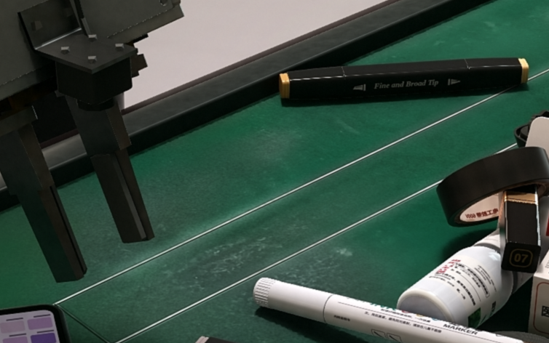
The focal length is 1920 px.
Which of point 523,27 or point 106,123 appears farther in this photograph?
point 523,27

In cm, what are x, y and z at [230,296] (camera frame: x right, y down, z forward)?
(-2.2, 6.3, 96.3)

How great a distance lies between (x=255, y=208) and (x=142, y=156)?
3.26 inches

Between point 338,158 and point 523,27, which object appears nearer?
point 338,158

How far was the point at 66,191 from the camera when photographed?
1045mm

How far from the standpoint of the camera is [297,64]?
114.4 cm

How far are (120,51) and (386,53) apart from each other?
40.2cm

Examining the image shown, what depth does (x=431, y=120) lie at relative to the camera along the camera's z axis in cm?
111.4

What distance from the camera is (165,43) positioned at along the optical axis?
2.79 metres

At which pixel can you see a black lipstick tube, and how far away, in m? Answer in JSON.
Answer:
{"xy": [517, 221], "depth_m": 0.934}

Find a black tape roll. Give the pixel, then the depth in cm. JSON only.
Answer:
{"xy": [479, 200], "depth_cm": 95.8}

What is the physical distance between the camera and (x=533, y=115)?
1060 mm

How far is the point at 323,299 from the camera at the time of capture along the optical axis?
0.93m

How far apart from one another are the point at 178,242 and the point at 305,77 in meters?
0.17

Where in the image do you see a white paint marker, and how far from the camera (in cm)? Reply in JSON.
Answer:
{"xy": [340, 308], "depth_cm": 92.0}

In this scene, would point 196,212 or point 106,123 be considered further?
point 196,212

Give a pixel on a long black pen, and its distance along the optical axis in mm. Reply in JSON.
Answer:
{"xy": [378, 78], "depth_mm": 1127}

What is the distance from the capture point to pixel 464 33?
1.21m

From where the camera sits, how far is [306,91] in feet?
3.69

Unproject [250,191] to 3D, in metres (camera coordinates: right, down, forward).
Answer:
(-0.013, 0.011, 1.047)

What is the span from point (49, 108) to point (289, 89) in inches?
8.59
